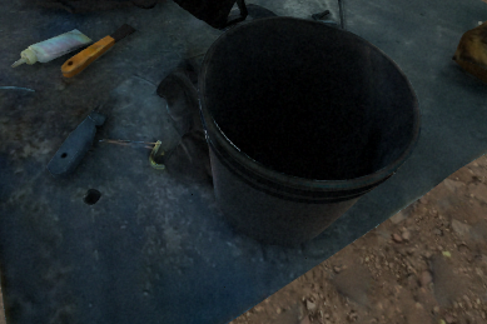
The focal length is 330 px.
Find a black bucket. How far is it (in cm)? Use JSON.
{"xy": [323, 131], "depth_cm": 42.5}
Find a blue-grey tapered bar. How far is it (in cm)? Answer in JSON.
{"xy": [85, 138], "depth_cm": 42.8}
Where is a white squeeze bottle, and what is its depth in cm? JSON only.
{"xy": [70, 43], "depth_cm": 54.3}
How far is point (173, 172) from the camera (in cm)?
42.1
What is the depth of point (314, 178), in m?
0.431
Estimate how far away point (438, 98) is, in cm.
55.0
